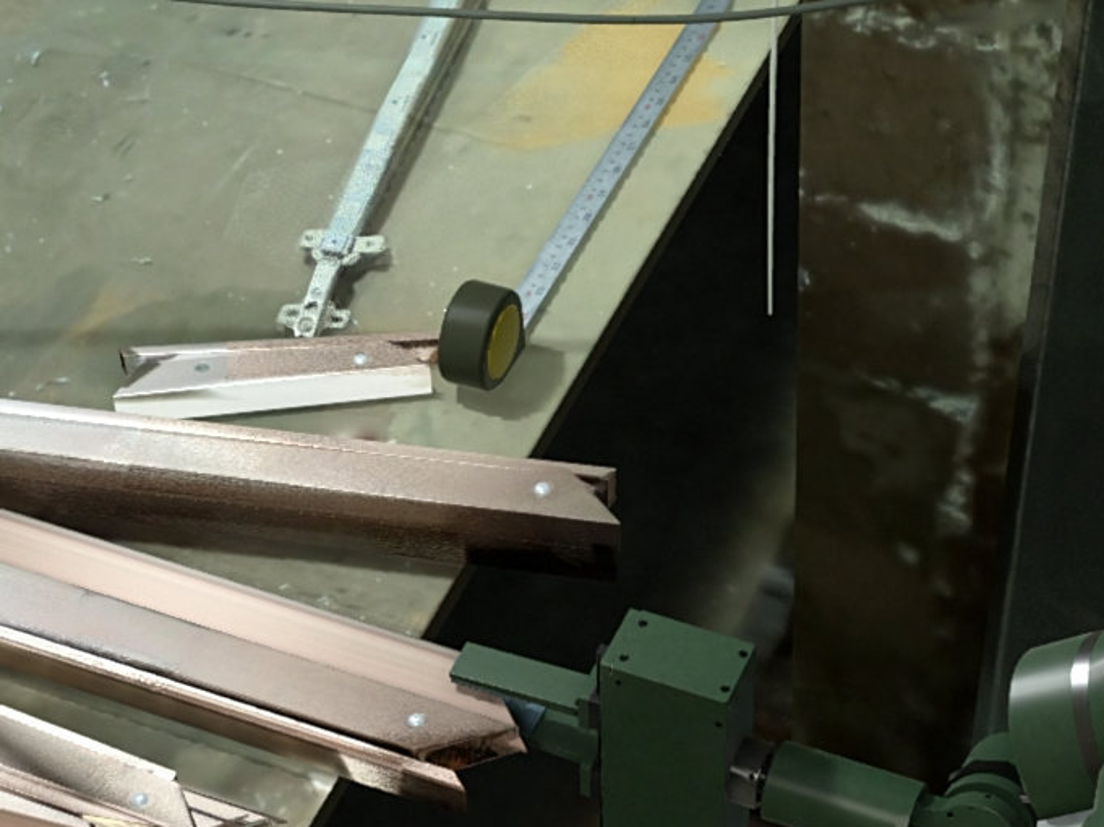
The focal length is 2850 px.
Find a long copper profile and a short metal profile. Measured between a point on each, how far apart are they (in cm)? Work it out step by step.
Long copper profile: pixel (355, 495), depth ~ 160.2 cm
Short metal profile: pixel (253, 367), depth ~ 170.6 cm
Offset in the image plane ~ 10.8 cm
Depth offset = 170.6 - 160.2 = 10.4 cm
Straight-line distance = sqrt(offset in the image plane**2 + depth offset**2) = sqrt(10.8**2 + 10.4**2) = 15.0 cm
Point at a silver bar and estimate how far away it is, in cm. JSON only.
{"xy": [373, 169], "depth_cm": 184.7}
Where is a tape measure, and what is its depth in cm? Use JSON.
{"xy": [477, 307], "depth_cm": 168.1}
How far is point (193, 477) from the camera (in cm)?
161.5
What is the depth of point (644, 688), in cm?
146.5
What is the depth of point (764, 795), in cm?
149.3
